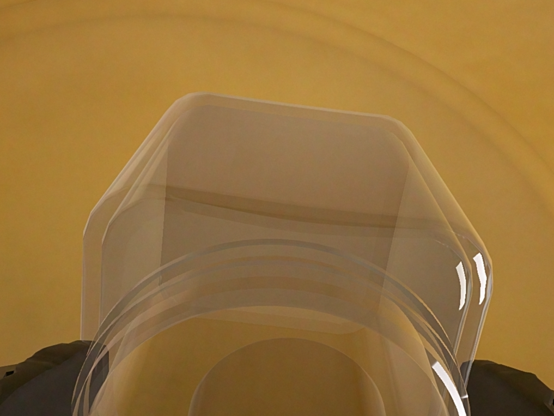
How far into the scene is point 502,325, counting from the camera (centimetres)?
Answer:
22.7 centimetres, roughly.
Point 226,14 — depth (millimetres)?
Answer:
I'd say 184 millimetres.
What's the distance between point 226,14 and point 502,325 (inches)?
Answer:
Roughly 5.7 inches.
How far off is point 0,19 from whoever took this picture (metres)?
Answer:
Depth: 0.184 metres.
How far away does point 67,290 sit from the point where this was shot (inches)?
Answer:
About 8.8 inches from the camera.
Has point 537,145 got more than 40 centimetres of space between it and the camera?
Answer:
Nope
